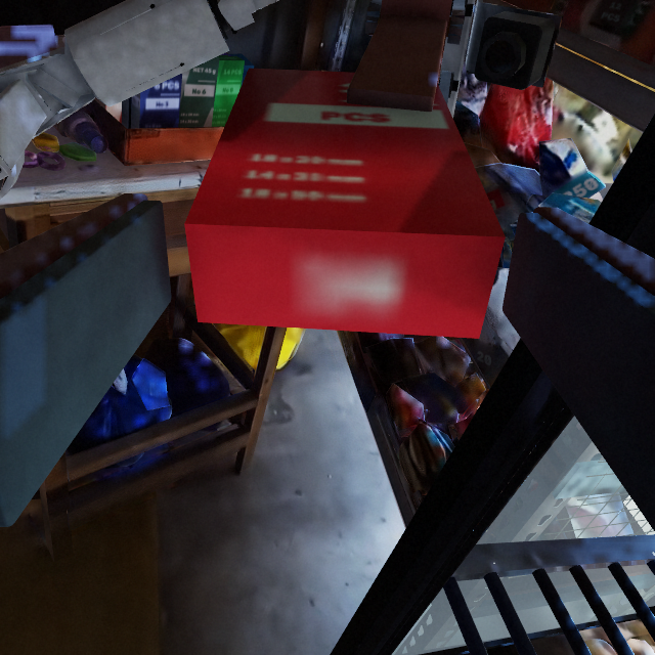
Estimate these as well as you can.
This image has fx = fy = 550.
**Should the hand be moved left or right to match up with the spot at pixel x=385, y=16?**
Right.

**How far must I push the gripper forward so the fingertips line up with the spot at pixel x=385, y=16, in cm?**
9.6 cm.

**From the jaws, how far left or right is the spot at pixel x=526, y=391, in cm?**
11.3 cm right.

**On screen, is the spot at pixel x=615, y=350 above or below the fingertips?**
Below.

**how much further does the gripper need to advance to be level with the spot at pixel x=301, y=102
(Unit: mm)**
40 mm.

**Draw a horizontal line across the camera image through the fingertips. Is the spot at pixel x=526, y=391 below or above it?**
Below.

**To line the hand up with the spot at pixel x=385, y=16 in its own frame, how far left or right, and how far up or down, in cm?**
1.5 cm right; 4.7 cm up.

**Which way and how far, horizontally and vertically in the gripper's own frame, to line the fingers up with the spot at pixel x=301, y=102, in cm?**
0.9 cm left; 2.4 cm up.

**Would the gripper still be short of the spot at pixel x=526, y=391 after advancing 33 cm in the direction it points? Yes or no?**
No.

